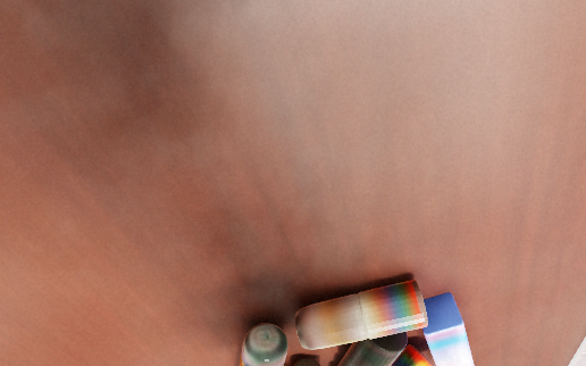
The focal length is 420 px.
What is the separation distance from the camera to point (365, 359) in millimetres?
203

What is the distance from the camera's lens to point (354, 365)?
21.0 centimetres

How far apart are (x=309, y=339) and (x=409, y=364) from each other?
0.230 feet

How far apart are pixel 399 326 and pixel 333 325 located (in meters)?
0.03

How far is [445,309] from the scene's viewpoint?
19.6cm

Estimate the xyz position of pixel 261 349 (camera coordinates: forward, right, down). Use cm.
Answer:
(19.4, -1.4, 8.1)

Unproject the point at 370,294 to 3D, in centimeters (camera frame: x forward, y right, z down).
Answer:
(18.7, 3.7, 5.4)

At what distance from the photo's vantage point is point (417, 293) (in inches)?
7.10

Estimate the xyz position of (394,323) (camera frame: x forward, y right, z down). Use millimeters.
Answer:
(180, 46, 65)

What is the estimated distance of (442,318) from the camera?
193 mm

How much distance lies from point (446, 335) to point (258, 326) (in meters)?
0.09

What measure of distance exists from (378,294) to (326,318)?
26mm

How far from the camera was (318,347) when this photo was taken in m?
0.19

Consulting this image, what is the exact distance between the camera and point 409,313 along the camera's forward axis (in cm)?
17.8

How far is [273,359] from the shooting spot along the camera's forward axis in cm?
19.3

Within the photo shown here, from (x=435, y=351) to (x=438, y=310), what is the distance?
0.076 ft

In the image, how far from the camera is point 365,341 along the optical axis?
201 mm
